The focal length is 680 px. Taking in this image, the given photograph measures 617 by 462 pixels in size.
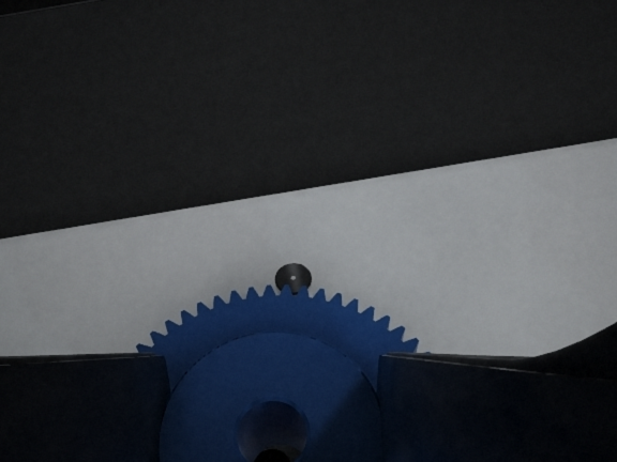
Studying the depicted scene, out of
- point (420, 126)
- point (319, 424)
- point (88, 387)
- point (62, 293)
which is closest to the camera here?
point (88, 387)

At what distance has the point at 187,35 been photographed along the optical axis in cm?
22.7

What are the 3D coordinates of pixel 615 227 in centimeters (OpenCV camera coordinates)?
(7.7, -0.1, 17.0)

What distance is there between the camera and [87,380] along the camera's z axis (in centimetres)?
7.0

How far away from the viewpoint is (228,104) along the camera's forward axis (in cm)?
20.8

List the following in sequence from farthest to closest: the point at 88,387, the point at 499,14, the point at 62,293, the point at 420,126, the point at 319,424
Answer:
the point at 499,14, the point at 420,126, the point at 62,293, the point at 319,424, the point at 88,387

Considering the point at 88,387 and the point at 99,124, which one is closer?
the point at 88,387

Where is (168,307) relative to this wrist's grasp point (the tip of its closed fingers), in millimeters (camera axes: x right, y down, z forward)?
(-26, -5, 55)

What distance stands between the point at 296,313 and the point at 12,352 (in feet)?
0.242

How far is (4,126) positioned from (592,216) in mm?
168

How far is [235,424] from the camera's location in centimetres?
10.0

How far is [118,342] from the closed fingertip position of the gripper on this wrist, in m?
0.062

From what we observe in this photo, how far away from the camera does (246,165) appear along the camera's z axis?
0.635 ft

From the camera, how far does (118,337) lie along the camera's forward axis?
0.513 ft

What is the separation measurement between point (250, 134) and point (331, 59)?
0.132 ft

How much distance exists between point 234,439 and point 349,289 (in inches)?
2.70

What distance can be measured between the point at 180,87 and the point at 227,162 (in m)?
0.035

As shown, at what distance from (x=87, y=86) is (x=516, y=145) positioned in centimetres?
13.2

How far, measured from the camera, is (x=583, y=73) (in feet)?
0.694

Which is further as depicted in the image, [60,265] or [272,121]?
[272,121]

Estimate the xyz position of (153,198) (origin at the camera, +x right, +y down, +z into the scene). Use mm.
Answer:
(-42, -9, 187)

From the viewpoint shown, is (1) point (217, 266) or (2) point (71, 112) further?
(2) point (71, 112)

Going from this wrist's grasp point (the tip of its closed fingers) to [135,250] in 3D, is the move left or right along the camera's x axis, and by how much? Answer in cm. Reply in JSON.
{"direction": "left", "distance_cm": 3.6}

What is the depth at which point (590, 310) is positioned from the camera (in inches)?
6.18

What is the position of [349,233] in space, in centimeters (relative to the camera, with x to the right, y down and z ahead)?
(1.0, 0.1, 17.1)

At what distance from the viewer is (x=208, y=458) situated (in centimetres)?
9.7

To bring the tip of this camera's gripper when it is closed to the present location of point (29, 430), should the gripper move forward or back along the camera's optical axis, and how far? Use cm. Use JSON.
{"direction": "back", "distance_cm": 4.8}
